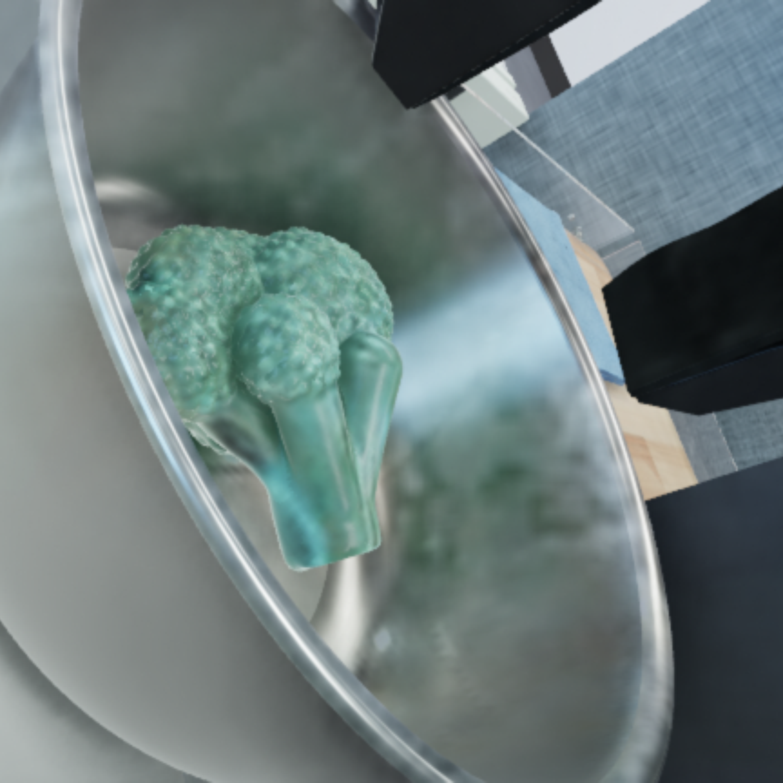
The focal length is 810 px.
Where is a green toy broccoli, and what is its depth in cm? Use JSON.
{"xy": [216, 330], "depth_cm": 10.9}
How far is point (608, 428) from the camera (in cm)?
14.2
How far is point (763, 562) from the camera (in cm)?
14.4
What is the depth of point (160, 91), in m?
0.13
